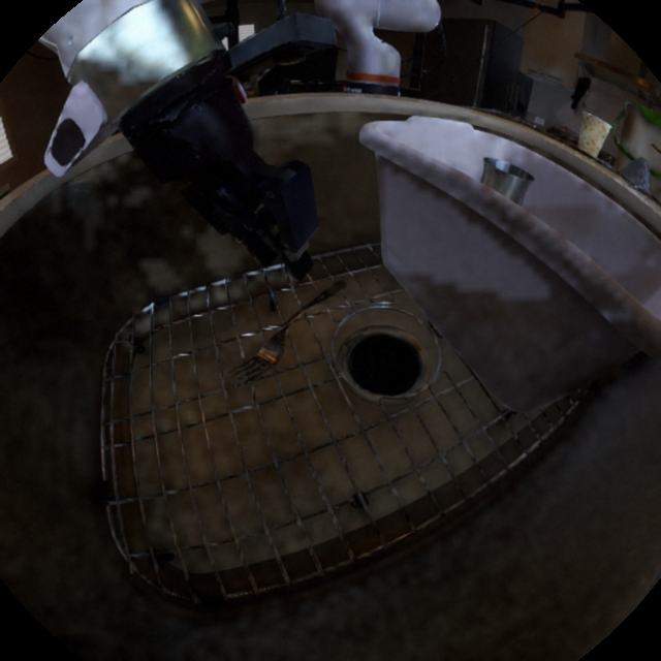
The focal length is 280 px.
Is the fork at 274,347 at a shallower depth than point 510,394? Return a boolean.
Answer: false
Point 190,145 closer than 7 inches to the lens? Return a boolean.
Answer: true
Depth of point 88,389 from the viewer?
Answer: about 9.3 inches
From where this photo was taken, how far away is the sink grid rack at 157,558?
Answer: about 6.0 inches
